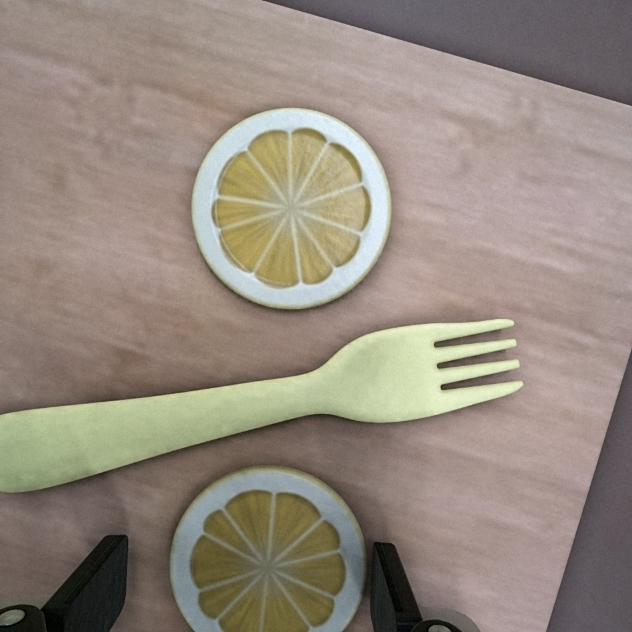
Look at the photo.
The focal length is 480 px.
### is the point at <626, 602> more distant from the lens than the point at <383, 556>
yes

### From the camera, how far is the pale yellow fork located at <397, 357>?
That's 0.139 meters.

### From the camera, how far is the point at <284, 293>?
Looks like 0.139 meters.

### How far is the point at <58, 352> from where the picture was taken?
Maybe 0.144 meters.

